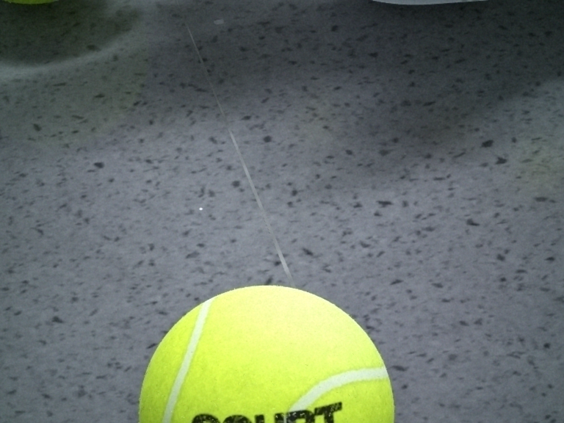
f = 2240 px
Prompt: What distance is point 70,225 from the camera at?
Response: 69.2 cm

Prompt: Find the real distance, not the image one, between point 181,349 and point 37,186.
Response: 14.7 cm

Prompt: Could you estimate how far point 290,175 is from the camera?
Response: 70.2 cm

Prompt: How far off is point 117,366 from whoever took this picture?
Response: 65.0 cm

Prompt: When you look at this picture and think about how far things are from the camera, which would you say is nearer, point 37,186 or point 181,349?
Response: point 181,349

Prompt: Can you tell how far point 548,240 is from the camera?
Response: 67.7 cm

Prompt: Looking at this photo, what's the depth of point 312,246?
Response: 68.0 cm

